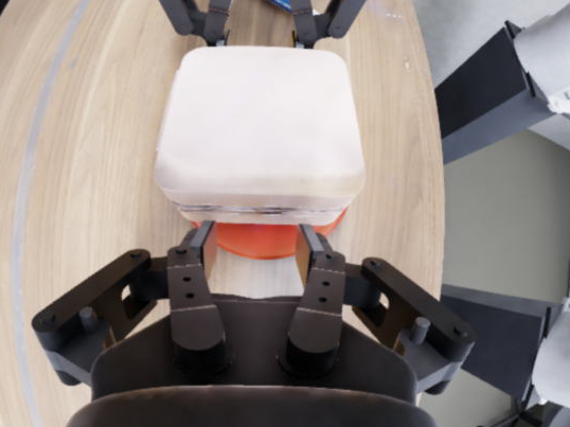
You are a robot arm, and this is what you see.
[INFO] extra camera distance the surface at (122, 56) compared to the surface at (277, 189): 5.0 in
[INFO] estimated depth of the pale pink box @ (285, 104): 5.2 in
[INFO] the surface at (324, 219) behind the surface at (220, 123) (depth): 1.2 in
[INFO] the surface at (126, 127) distance to camera: 9.4 in
[INFO] the surface at (16, 45) distance from viewpoint: 9.1 in
[INFO] the surface at (220, 123) / the pale pink box @ (285, 104) distance: 1.3 in
